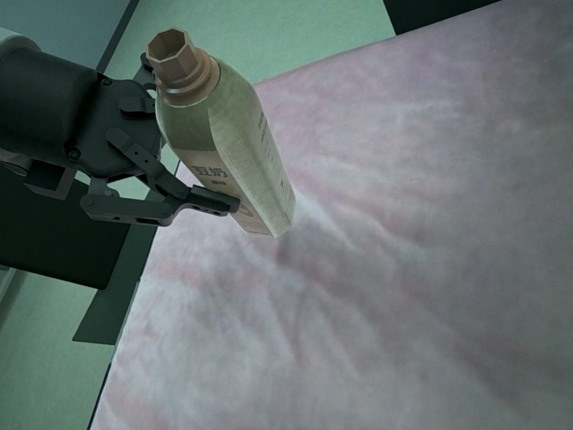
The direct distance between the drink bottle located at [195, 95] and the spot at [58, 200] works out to 40.3 inches.
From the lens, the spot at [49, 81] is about 8.4 inches away.
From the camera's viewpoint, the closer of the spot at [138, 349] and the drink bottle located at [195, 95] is the drink bottle located at [195, 95].
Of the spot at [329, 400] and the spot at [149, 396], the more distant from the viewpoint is the spot at [149, 396].
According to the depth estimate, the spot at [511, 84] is 12.9 inches from the camera.
